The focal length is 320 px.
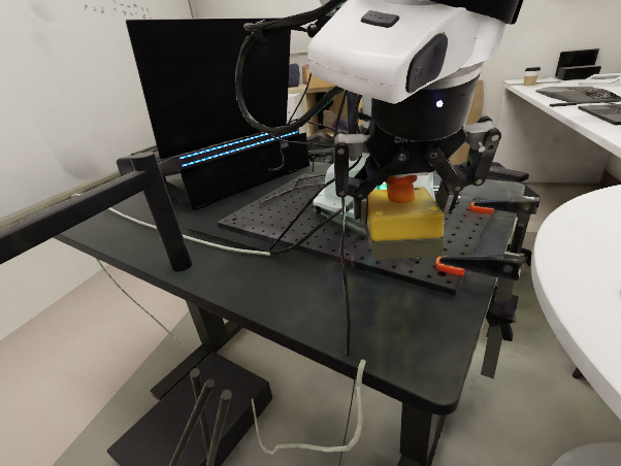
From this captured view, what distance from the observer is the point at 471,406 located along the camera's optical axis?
3.405 feet

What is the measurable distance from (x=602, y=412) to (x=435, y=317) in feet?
3.463

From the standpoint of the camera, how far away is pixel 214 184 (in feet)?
2.511

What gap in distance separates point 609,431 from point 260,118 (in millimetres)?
1335

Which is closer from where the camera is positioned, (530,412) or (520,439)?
(520,439)

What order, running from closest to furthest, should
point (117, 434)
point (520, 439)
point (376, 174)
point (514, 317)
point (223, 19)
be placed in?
point (376, 174) < point (514, 317) < point (223, 19) < point (520, 439) < point (117, 434)

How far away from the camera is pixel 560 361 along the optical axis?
114.4cm

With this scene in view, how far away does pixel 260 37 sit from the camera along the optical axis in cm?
26.4

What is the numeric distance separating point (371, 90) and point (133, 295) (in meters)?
1.918

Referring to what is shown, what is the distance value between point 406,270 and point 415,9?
0.345m

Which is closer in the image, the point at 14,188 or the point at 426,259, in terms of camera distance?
the point at 426,259

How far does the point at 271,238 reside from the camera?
1.902 ft

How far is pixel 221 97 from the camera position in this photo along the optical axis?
71.9 cm

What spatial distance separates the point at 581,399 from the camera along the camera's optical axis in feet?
3.341

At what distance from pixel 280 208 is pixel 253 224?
0.254 ft

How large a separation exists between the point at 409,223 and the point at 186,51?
55.6 centimetres

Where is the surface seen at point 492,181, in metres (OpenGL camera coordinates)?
(0.411, 0.115, -0.723)

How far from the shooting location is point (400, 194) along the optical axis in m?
0.334

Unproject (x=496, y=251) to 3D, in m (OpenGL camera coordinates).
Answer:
(0.287, -0.028, -0.493)

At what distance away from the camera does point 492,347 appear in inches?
18.79

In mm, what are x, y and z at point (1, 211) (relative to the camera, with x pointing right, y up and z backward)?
(-1420, 96, -1529)

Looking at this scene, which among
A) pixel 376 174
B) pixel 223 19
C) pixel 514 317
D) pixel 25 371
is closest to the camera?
pixel 376 174

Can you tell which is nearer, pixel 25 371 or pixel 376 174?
pixel 376 174
